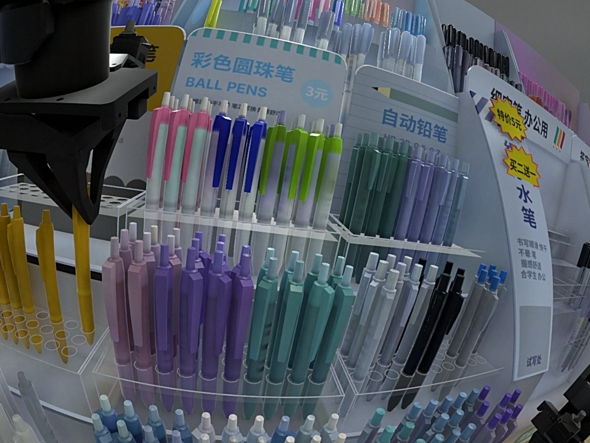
Question: Of the spot at pixel (385, 341) and the teal ballpoint pen at pixel (262, 335), which lies nearer to the camera?
Answer: The teal ballpoint pen at pixel (262, 335).

Question: What's the spatial distance between the blue-topped ballpoint pen at pixel (216, 167) and the yellow pen at pixel (85, 277)?
Answer: Looks like 132mm.

Question: Depth of the spot at pixel (217, 148) from the viewer?
Answer: I'd say 218mm.

Question: what is the distance from camera to the green-topped ballpoint pen at pixel (325, 195) minus the distance to the light grey pen at pixel (379, 309)
Answer: The green-topped ballpoint pen at pixel (325, 195) is farther by 53mm.

Question: What's the 3D distance the spot at pixel (466, 309) to the green-topped ballpoint pen at pixel (325, 195)?
Answer: Best guess: 169mm.

